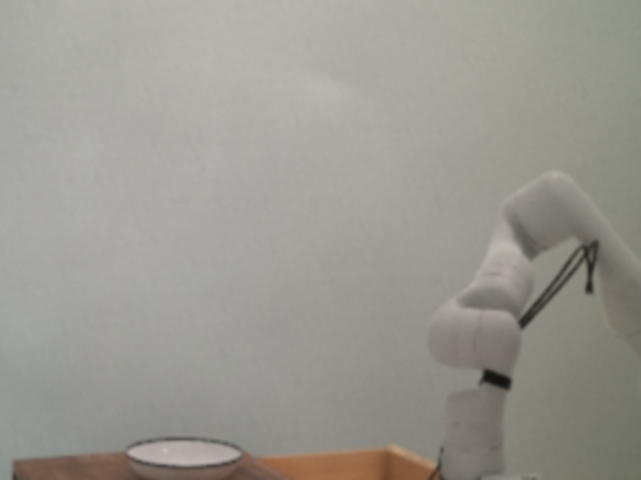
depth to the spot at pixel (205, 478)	1.54 m
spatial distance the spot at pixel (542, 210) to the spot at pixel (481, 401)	0.34 m
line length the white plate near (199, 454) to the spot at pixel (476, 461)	0.59 m
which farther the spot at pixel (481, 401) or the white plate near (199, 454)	the white plate near (199, 454)
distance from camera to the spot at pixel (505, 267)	1.33 m
